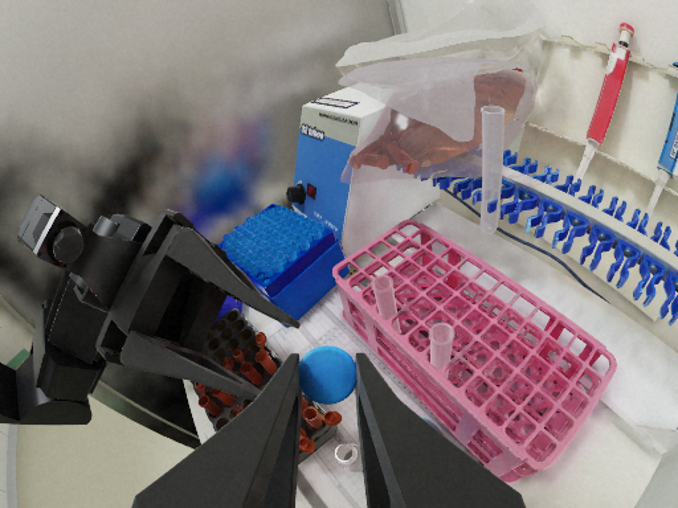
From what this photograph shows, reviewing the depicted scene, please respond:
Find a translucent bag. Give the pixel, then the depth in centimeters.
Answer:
[450, 65], 21.4 centimeters

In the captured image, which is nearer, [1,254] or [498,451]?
[498,451]

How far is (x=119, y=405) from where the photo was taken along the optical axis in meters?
0.50

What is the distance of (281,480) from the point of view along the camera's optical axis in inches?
2.95

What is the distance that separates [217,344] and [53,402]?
0.25 metres

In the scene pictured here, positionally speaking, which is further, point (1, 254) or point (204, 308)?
point (1, 254)

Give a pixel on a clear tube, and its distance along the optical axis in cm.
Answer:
(491, 164), 19.4 cm

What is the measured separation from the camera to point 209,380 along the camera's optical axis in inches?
5.26

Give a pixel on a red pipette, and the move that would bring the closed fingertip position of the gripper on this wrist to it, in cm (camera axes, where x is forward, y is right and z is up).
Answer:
[613,68], offset (7.4, 27.9, 22.7)

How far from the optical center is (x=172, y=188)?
38.9 centimetres

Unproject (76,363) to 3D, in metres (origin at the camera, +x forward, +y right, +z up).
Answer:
(0.247, -0.300, -0.125)

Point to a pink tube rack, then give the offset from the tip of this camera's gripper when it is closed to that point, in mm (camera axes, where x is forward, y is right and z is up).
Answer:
(450, 406), offset (97, 88, -75)

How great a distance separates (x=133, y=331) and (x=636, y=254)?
31.8 centimetres

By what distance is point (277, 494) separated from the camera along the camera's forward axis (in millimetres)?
72

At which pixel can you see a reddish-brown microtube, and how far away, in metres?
[240,353], 0.269 metres

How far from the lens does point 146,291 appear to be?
0.14 metres

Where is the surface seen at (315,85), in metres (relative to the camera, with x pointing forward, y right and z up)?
(0.427, -0.036, 0.260)

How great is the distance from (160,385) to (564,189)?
73.6cm

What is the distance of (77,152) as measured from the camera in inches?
11.19

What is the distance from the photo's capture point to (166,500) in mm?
33

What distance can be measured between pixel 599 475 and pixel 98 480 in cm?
199.6
